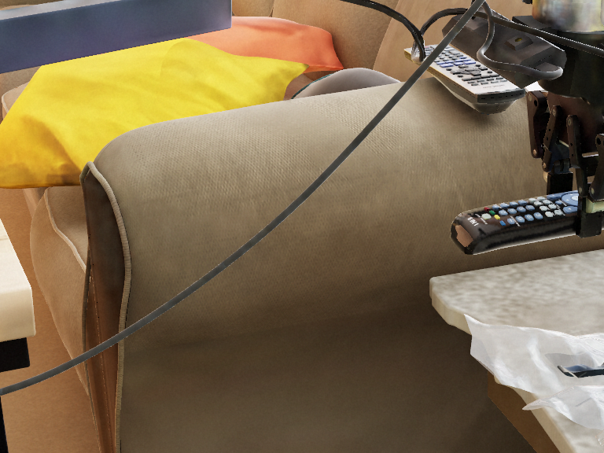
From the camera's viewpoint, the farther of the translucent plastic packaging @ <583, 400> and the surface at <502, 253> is the surface at <502, 253>.
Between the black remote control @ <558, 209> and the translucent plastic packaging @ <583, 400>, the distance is 0.191 m.
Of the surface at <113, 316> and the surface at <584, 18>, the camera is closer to the surface at <584, 18>.
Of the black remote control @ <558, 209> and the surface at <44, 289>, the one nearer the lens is the black remote control @ <558, 209>.
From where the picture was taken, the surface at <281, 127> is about 1.157 m away.
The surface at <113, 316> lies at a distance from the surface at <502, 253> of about 0.393 m.
